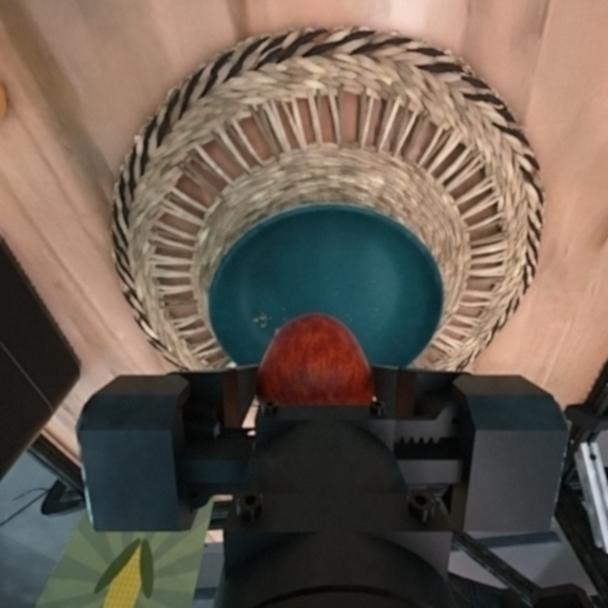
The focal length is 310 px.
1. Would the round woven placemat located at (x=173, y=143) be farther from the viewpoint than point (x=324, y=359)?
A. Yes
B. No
A.
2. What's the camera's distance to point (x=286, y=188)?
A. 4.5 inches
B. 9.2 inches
B.
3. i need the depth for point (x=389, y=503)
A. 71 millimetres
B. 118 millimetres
A.
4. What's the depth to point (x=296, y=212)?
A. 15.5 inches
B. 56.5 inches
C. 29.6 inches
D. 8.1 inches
D.
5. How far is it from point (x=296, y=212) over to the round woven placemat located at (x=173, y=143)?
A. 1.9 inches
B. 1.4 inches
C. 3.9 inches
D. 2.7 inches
C.
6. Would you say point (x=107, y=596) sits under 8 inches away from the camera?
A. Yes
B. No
B.
